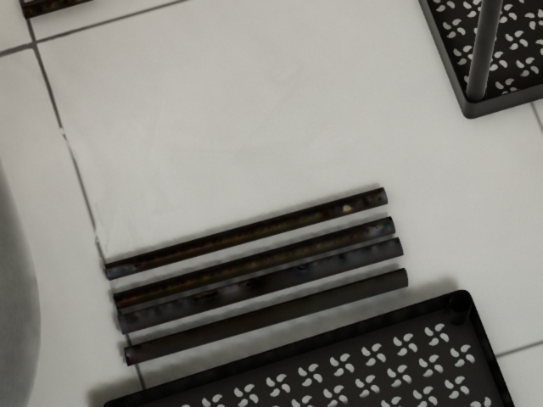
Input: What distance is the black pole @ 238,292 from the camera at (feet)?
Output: 6.5 ft
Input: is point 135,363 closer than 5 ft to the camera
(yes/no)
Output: no
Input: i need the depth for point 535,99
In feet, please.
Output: 6.8 ft
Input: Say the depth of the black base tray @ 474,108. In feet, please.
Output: 6.7 ft
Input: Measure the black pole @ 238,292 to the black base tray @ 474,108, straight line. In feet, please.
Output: 1.0 ft
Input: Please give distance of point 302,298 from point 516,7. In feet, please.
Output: 1.3 ft
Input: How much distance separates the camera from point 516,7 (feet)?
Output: 6.9 ft
